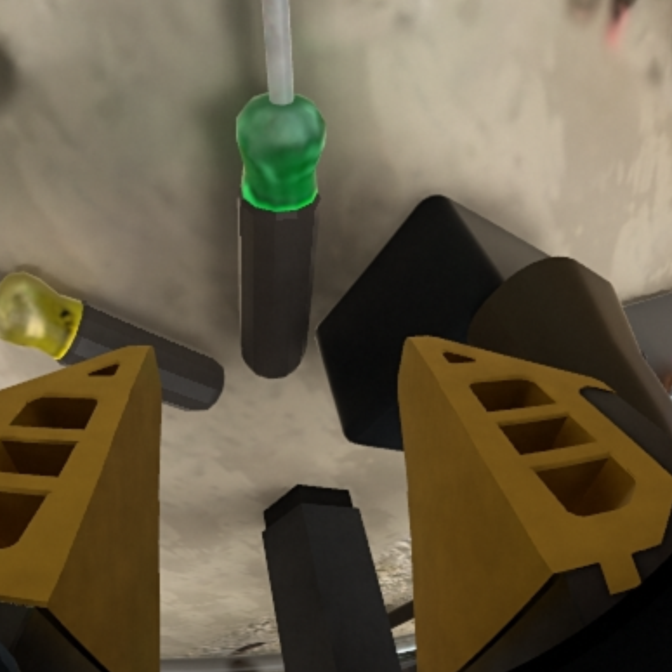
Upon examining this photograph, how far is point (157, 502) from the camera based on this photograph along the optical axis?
0.306 feet

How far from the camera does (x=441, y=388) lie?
0.08m

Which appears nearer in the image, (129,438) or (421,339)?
(129,438)

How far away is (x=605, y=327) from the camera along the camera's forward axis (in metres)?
0.14

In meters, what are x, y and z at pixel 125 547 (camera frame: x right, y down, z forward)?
(-0.026, 0.029, 0.068)

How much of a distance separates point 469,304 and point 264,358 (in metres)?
0.07

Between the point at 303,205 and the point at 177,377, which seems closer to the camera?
the point at 303,205

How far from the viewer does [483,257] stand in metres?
0.16

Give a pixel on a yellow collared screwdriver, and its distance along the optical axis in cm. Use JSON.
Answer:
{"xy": [85, 336], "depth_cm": 16.8}

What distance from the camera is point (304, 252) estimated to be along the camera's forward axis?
0.530 feet

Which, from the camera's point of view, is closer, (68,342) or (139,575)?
(139,575)

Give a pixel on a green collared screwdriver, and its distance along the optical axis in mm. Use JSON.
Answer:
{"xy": [283, 164], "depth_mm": 136}

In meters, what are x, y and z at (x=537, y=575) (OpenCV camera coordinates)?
(0.019, 0.023, 0.048)

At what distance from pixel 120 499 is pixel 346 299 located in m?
0.14

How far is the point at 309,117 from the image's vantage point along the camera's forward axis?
0.13 metres

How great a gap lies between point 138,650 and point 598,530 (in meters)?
0.06

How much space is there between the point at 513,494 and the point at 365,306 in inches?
5.51

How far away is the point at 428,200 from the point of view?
182 millimetres

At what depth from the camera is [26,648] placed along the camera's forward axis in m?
0.04
